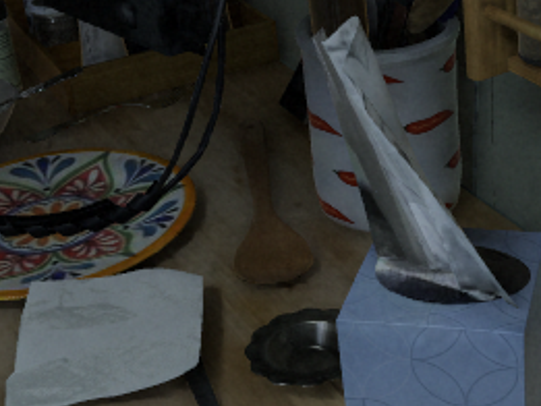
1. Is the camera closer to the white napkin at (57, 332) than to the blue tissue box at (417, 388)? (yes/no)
No.
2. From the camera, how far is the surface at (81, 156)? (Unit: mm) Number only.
1122
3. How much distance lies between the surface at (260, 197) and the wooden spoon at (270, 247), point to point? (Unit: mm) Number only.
85
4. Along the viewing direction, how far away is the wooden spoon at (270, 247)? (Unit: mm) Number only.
950
